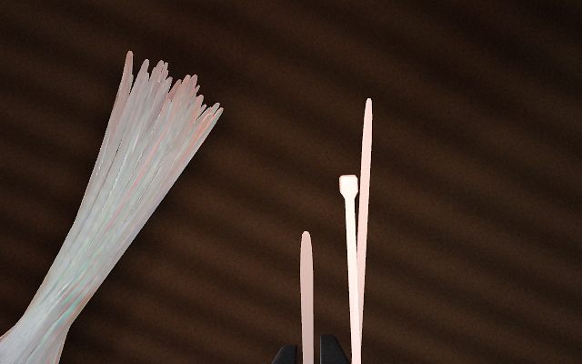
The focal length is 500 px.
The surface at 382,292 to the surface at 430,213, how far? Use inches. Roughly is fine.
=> About 1 inch, straight-line.
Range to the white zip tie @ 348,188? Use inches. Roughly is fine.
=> 5 inches or so.
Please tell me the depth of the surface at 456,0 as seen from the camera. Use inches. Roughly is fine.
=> It's 4 inches away.
